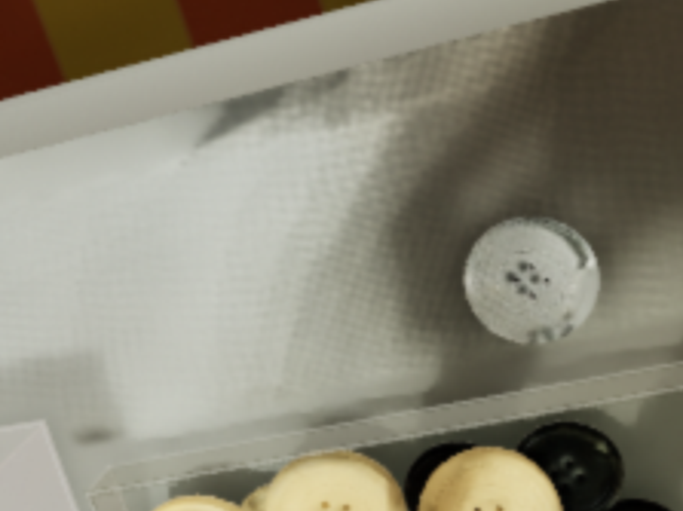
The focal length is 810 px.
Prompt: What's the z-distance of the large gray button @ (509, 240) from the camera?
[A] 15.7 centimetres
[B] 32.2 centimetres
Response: A

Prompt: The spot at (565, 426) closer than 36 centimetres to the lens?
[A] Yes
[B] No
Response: A

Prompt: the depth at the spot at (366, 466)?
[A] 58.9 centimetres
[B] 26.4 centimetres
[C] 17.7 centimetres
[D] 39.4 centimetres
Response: C

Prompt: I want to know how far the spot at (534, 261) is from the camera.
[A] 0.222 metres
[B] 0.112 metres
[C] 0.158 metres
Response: C

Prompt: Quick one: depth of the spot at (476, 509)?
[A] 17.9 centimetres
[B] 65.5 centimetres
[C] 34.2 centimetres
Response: A

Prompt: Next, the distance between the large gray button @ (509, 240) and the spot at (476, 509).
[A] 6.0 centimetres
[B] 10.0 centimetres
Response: A

